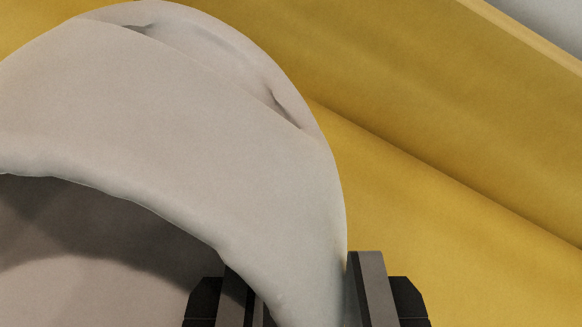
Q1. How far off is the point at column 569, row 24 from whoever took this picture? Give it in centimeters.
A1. 23 centimeters

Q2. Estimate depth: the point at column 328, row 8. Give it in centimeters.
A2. 21 centimeters

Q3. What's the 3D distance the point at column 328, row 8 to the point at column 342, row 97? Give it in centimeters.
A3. 5 centimeters

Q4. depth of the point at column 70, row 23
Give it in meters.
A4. 0.13 meters

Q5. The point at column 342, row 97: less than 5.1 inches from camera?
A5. no

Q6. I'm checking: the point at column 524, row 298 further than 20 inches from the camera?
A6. no

